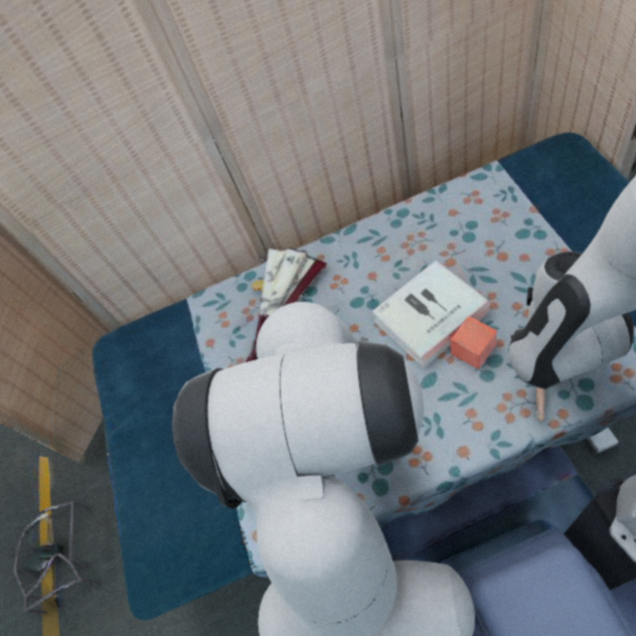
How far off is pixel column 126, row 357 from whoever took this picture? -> 4.5ft
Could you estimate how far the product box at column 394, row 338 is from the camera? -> 4.0ft
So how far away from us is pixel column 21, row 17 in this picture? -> 3.0ft
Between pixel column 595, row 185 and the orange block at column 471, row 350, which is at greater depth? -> Pixel column 595, row 185
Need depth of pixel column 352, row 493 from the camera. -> 1.5ft
